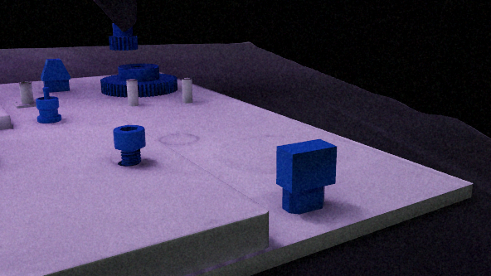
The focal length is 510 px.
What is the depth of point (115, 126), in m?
0.28
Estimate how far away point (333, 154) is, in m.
0.20
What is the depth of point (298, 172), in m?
0.20
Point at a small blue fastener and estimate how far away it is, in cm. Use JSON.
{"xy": [129, 136], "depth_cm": 21.2}
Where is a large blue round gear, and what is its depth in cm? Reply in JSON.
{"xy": [147, 87], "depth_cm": 41.1}
